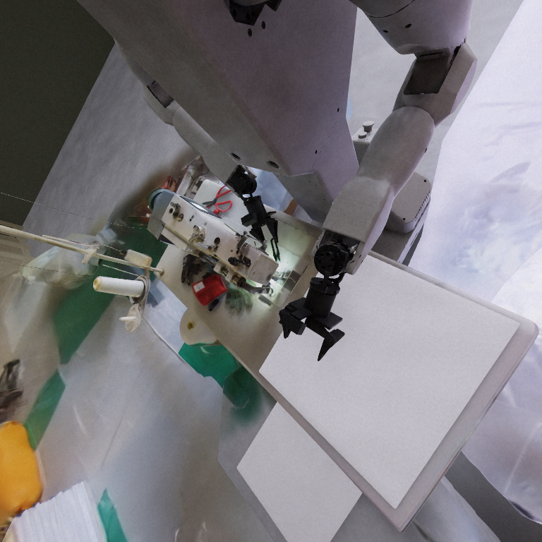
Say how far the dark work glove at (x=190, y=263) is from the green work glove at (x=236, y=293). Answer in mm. about 299 mm
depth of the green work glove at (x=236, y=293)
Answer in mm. about 823 mm
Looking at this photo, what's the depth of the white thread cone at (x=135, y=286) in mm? about 947 mm
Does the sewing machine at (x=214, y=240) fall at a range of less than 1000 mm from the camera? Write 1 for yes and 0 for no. 1
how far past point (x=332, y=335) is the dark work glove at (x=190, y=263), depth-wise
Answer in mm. about 538 mm
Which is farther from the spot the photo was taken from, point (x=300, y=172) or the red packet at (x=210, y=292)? the red packet at (x=210, y=292)
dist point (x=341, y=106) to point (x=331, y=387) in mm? about 691 mm
